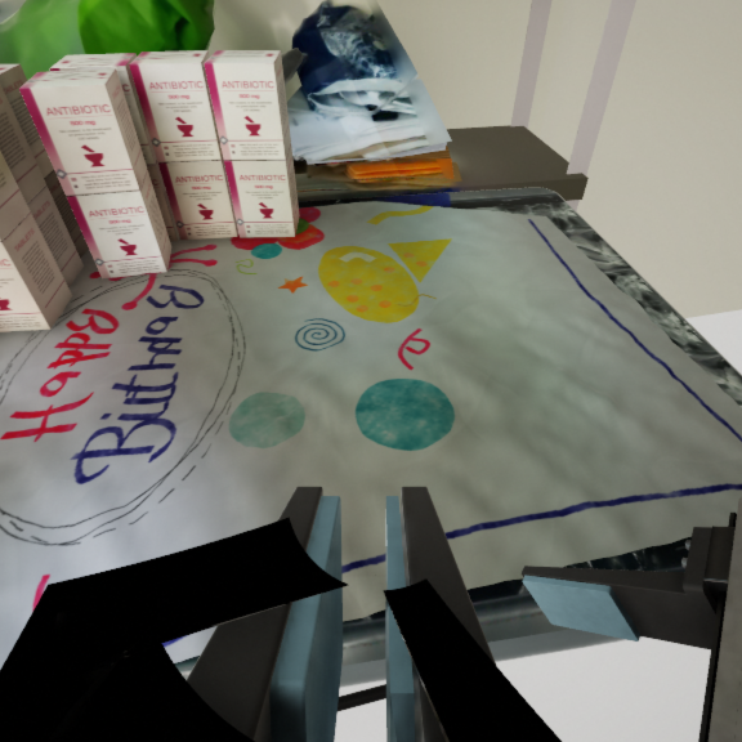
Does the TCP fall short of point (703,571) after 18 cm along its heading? no
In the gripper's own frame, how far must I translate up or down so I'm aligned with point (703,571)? 4.9 cm down
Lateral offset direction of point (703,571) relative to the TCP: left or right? right
